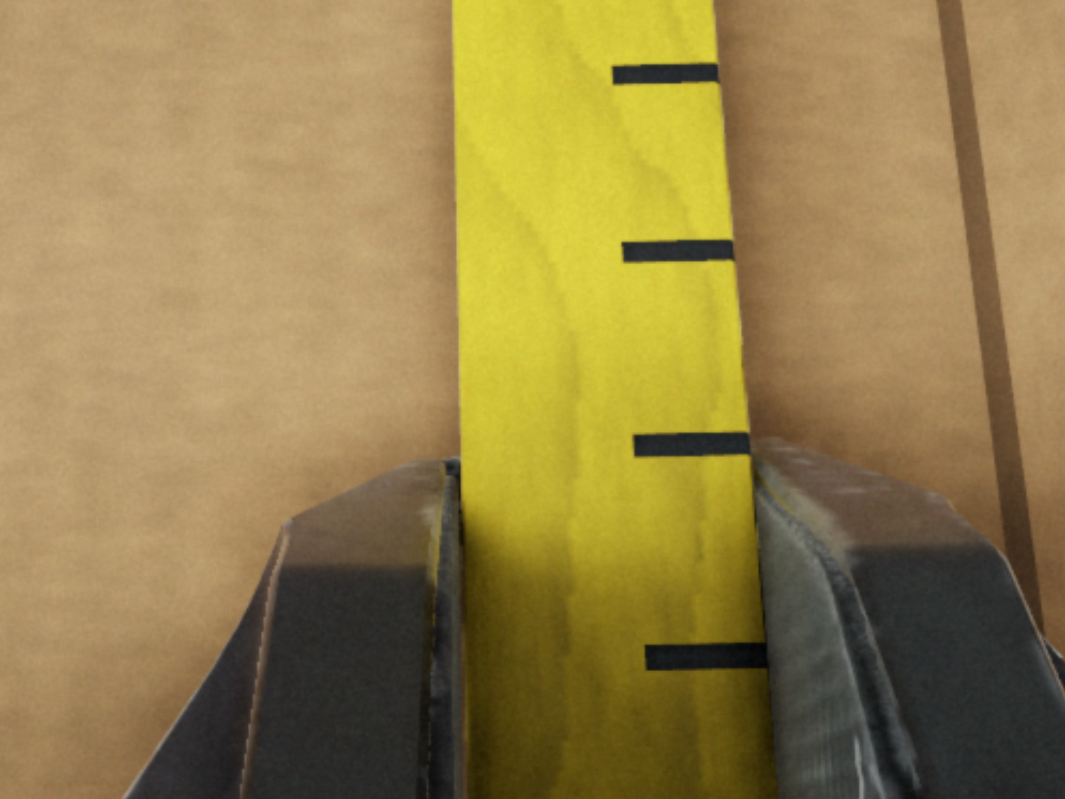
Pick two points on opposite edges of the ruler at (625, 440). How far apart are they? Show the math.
Real size ≈ 1.6 cm
Opposite edges: (460, 445), (749, 438)
Size in the image = √((749 − 460)² + (445 − 438)²) = 289 px
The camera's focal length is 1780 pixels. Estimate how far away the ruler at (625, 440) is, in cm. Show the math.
Depth = focal length × real size / size in the image = 1780 × 1.6 / 289 = 9.9 cm
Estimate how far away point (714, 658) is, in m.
0.093
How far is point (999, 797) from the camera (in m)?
0.064
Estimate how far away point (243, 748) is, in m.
0.076
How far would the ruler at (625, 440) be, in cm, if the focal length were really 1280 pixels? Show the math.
Depth = focal length × real size / size in the image = 1280 × 1.6 / 289 = 7.1 cm
